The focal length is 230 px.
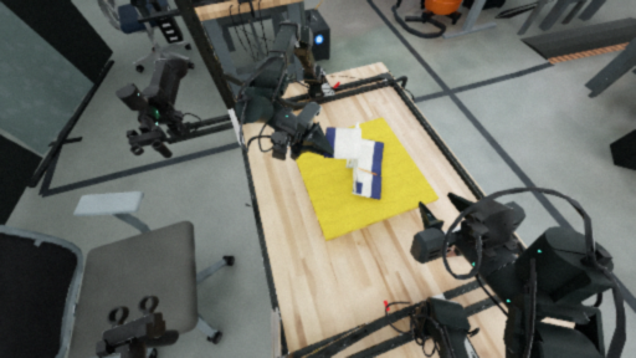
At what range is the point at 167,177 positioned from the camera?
1938 mm

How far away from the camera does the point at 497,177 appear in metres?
1.818

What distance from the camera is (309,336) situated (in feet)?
2.016

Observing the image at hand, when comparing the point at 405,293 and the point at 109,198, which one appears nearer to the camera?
the point at 405,293

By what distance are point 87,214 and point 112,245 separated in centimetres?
24.0

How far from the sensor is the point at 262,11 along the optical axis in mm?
1687

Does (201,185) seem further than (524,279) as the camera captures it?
Yes

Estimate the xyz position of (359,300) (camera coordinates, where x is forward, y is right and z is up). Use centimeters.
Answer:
(65.3, 11.9, -34.6)

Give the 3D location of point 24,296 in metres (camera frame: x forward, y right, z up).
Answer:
(0.811, -1.041, -0.416)

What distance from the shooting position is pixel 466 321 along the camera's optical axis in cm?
46.6

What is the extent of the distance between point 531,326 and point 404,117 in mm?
885

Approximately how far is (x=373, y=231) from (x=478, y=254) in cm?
46.8

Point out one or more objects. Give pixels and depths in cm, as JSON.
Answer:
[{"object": "yellow wooden platform", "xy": [401, 193], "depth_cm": 69.9}, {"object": "short trousers", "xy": [358, 157], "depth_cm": 53.0}]

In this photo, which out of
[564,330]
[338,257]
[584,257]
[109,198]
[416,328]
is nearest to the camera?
[584,257]

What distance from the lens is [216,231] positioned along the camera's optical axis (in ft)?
5.511

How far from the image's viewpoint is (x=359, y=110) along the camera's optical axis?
1.032m

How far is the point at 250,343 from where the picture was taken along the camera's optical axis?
1.332 m

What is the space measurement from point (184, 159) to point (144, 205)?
1.563ft
